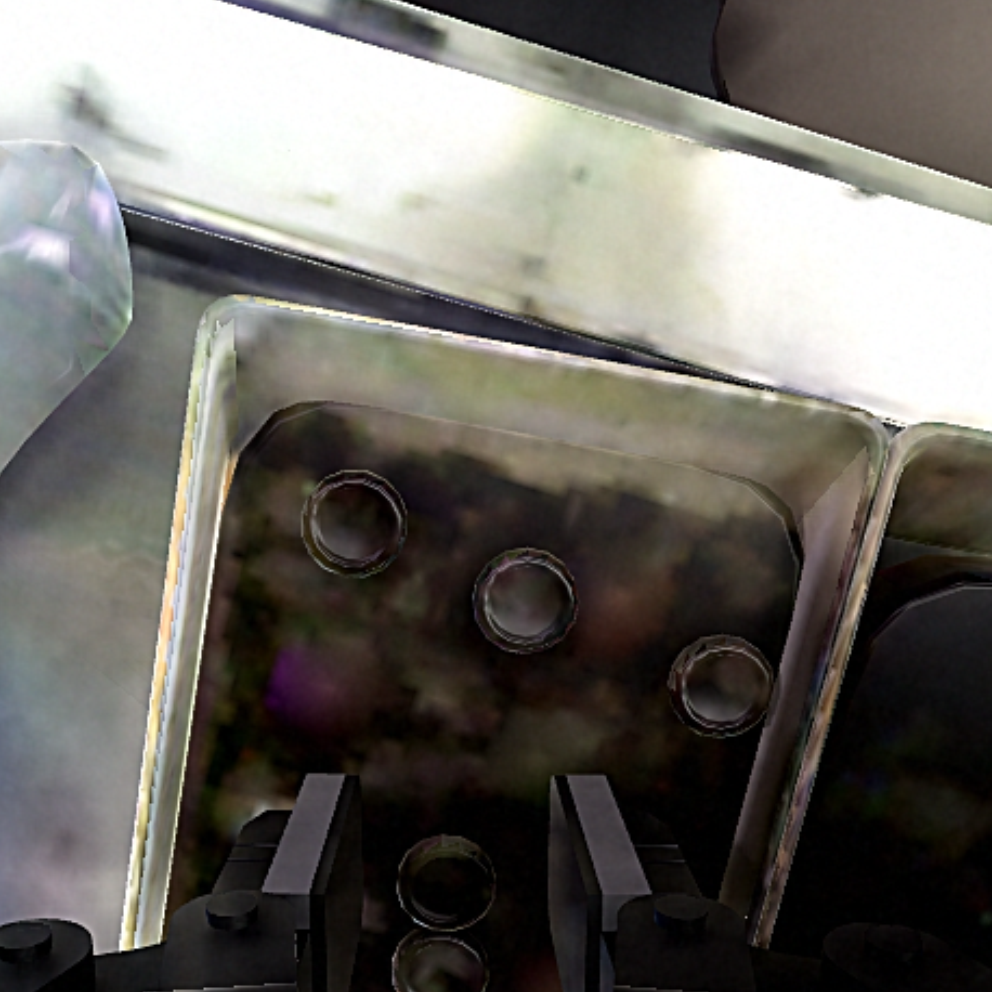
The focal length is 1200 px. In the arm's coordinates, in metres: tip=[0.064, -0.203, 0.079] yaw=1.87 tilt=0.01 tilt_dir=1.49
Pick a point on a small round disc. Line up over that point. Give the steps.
Small round disc: at (458, 886)
Going straight down, the gripper lands at: (454, 815)
Gap right in the image: about 0.001 m
Gap up in the image: about -0.010 m
Image right, in the arm's axes = (cos(yaw), sin(yaw)) = (cos(1.87), sin(1.87)) = (-0.295, 0.956)
Image up, in the arm's axes = (-sin(yaw), cos(yaw)) = (-0.956, -0.295)
Move = gap right * image right + gap up * image up = 0.001 * (-0.295, 0.956) + (-0.010) * (-0.956, -0.295) = (0.009, 0.004) m
New position = tip + move = (0.064, -0.203) + (0.009, 0.004) = (0.073, -0.199) m
Distance to move = sqrt(0.009^2 + 0.004^2) = 0.010 m
Lined up to begin with (within 0.02 m)? 0.010 < 0.02, so yes
